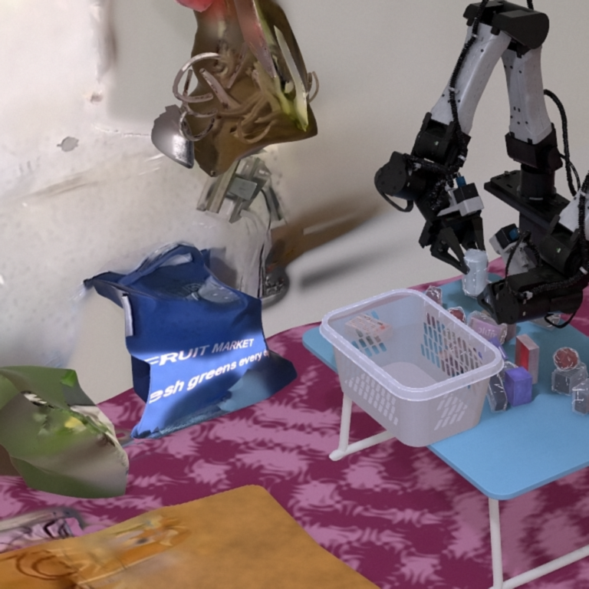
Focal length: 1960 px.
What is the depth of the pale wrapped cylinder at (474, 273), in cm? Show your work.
Actual size ≈ 7.6 cm
Edge pixels: (473, 295), (477, 249)
Size in pixels = sqrt((477 - 473)^2 + (295 - 249)^2) = 46 px
Depth = focal length * actual size / size in pixels = 1960 * 7.6 / 46 = 323.8 cm
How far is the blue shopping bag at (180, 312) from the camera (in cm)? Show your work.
Actual size ≈ 34.5 cm
Edge pixels: (155, 242), (218, 417)
Size in pixels = sqrt((218 - 155)^2 + (417 - 242)^2) = 186 px
Depth = focal length * actual size / size in pixels = 1960 * 34.5 / 186 = 363.5 cm
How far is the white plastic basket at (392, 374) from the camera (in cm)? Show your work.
Actual size ≈ 30.1 cm
Edge pixels: (334, 309), (480, 417)
Size in pixels = sqrt((480 - 334)^2 + (417 - 309)^2) = 182 px
Depth = focal length * actual size / size in pixels = 1960 * 30.1 / 182 = 324.2 cm
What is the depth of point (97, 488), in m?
3.391
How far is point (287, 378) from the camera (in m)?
3.715
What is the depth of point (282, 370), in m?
3.706
